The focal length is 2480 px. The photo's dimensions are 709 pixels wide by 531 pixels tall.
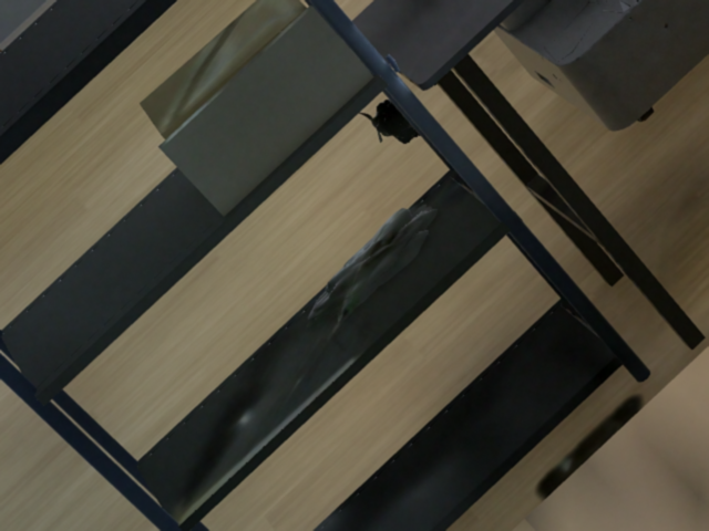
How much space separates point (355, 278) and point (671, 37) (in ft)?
3.072

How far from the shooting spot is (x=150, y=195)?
4252 millimetres

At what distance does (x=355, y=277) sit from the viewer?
14.240 ft

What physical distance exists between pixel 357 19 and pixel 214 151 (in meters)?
0.525

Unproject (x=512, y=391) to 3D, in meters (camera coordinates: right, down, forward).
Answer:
(0.287, 0.228, 4.501)

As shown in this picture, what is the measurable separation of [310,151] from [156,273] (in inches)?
12.58

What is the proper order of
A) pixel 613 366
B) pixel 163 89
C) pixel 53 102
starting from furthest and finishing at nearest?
pixel 613 366 > pixel 163 89 > pixel 53 102

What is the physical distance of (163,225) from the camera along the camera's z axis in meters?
4.132

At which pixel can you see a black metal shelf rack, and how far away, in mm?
(153, 229), 4145 mm

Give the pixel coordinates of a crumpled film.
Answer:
(403, 232)

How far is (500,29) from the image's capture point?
16.825 feet

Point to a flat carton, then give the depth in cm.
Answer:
(283,87), 396.4 cm

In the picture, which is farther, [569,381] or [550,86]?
[550,86]

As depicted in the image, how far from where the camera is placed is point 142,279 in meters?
4.037

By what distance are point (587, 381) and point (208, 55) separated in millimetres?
905

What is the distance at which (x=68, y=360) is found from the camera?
157.65 inches

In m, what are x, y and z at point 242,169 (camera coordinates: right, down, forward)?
(-0.181, -0.154, 3.986)

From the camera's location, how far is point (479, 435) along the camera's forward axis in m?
4.470

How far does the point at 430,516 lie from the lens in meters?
4.390

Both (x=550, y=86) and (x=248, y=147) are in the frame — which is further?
(x=550, y=86)
